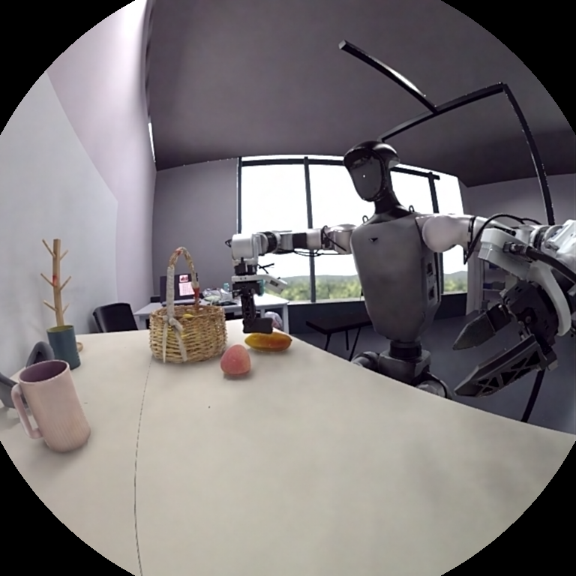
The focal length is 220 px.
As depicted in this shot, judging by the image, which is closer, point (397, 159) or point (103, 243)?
point (397, 159)

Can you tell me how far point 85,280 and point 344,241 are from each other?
1.13 meters

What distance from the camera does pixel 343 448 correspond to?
0.20m

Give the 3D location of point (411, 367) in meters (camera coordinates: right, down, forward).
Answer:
(0.301, 0.195, 0.467)

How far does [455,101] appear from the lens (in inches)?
27.30

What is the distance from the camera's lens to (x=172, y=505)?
0.11 meters

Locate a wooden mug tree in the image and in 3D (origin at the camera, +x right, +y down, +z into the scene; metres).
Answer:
(58, 307), at (-0.654, 0.054, 0.397)

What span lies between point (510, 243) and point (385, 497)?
22.3 centimetres

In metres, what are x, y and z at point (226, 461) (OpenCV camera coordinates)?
(-0.065, 0.182, 0.180)

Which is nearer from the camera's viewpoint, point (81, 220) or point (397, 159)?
point (397, 159)

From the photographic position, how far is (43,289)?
0.40 m

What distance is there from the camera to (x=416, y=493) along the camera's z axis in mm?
114

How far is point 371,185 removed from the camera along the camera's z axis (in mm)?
431

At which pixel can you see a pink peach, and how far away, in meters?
(240, 361), 0.386 meters

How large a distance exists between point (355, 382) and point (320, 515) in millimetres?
257

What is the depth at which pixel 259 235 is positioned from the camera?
1.776ft

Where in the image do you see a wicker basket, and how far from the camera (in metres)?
[213,351], 0.483 metres

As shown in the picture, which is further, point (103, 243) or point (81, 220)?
point (103, 243)

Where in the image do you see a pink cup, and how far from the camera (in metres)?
(64, 401), 0.139 metres

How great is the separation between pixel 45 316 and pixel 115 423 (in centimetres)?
56.4

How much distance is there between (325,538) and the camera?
0.293ft
